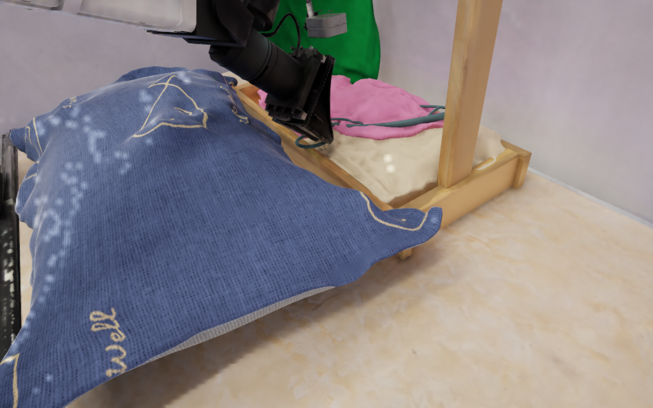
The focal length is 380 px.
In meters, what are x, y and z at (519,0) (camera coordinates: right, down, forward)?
(0.275, -0.289, 0.543)

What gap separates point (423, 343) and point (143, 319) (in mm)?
273

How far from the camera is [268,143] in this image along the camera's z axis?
0.495m

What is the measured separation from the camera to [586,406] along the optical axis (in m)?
0.337

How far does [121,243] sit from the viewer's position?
358mm

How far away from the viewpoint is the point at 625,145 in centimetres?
50.9

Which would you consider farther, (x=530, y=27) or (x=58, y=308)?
(x=530, y=27)

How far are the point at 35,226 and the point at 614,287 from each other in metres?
0.678

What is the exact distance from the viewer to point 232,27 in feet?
1.247

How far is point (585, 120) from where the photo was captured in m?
0.538

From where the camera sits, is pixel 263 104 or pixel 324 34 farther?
pixel 263 104

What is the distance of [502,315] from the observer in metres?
0.413

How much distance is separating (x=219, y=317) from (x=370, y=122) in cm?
40.0

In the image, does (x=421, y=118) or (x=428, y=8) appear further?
(x=428, y=8)

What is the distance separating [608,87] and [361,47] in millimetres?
401

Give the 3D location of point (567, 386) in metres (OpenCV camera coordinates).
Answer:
(0.222, 0.168, 0.352)

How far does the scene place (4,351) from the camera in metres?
0.448
